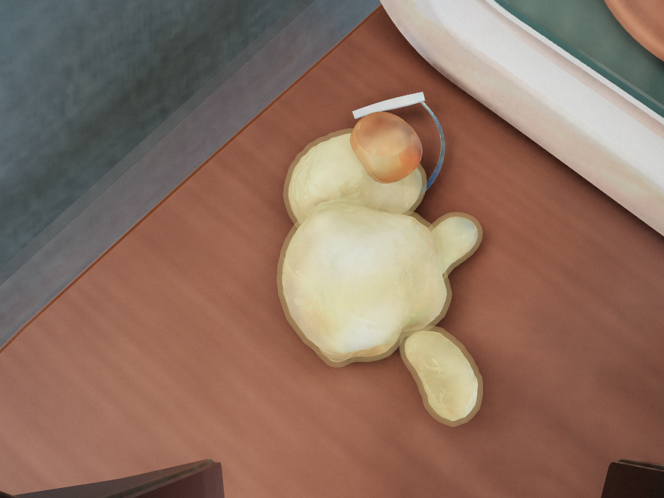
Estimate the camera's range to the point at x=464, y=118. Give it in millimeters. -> 222mm
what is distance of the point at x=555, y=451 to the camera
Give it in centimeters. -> 19.0cm
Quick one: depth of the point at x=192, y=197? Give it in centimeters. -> 21.1cm
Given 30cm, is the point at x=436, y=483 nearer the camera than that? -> Yes
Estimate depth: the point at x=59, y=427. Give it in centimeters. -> 18.9cm
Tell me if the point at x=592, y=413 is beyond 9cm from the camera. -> Yes
